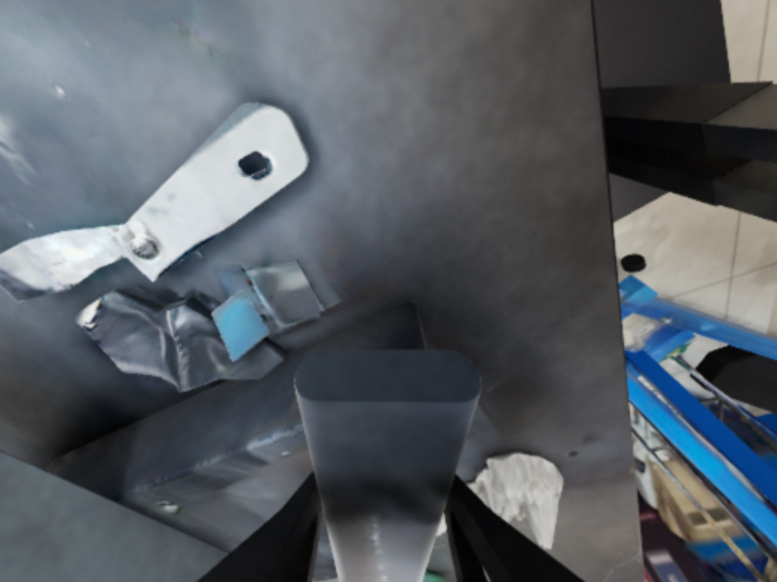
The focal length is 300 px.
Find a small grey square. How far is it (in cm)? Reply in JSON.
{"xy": [303, 302], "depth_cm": 16.3}
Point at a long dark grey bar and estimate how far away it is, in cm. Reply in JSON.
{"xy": [401, 417], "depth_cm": 7.6}
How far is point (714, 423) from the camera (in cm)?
101.7
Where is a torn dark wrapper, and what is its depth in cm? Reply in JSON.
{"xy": [168, 351], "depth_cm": 16.8}
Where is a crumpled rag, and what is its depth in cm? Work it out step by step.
Position in the image: (512, 474)
Edges: (487, 460), (557, 512)
Size in the image = √((557 − 487)² + (512 − 460)²) = 87 px
Real size ≈ 7.3 cm
Depth = focal length × real size / size in the image = 300 × 7.3 / 87 = 25.2 cm
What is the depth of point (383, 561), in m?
0.14
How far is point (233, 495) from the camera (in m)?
0.16
